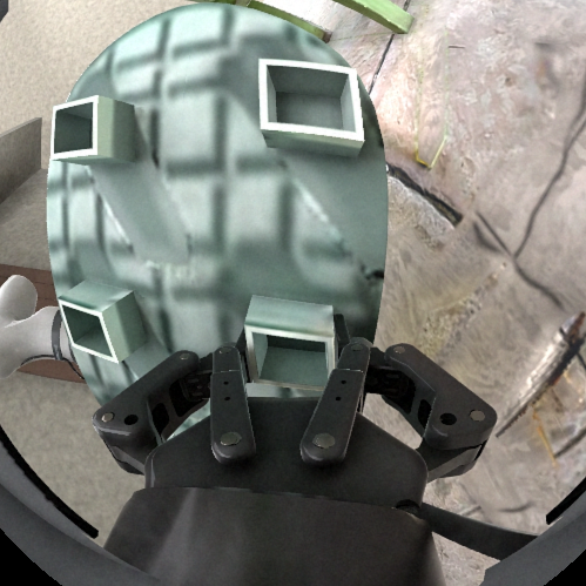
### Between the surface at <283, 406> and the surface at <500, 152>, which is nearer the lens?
surface at <283, 406>

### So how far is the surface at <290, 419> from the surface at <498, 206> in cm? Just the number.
27.4

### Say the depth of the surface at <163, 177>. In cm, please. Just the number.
14.0

